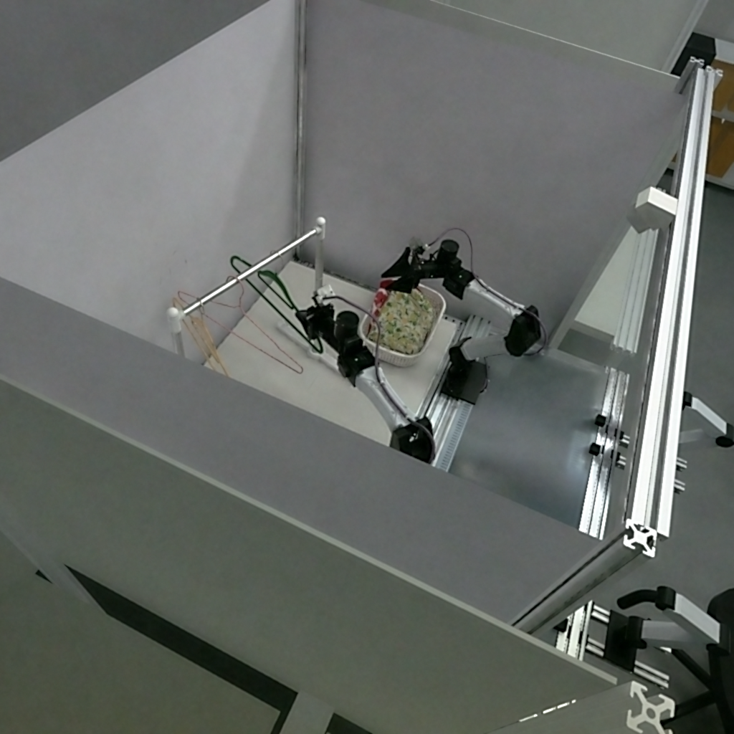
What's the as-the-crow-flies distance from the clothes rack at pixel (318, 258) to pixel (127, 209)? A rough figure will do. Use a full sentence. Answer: Pixel (127, 209) lies at a distance from the clothes rack at pixel (318, 258) of about 0.5 metres.
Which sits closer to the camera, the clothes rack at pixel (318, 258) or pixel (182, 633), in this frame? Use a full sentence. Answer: In the comparison between the clothes rack at pixel (318, 258) and pixel (182, 633), the closer to the camera is the clothes rack at pixel (318, 258).
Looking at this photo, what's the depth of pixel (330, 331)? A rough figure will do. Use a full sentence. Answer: From the viewpoint of this photo, pixel (330, 331) is 1.4 metres away.
